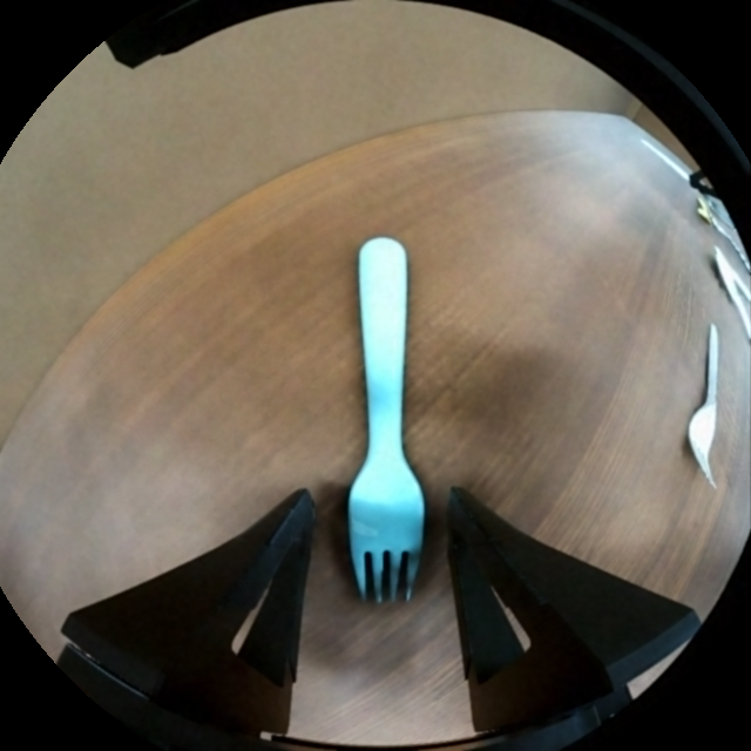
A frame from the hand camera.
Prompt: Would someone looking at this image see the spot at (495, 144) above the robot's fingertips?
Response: yes

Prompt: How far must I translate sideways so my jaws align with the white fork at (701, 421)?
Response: 7.9 in to the right

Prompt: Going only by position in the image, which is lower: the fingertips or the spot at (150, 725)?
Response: the spot at (150, 725)

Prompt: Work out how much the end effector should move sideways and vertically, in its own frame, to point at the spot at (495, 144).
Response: 4.2 in to the right, then 7.9 in up

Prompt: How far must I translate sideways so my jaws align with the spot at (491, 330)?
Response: 2.0 in to the right

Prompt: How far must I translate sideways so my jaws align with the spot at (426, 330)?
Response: 0.8 in to the right

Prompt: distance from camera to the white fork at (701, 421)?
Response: 4.0 in

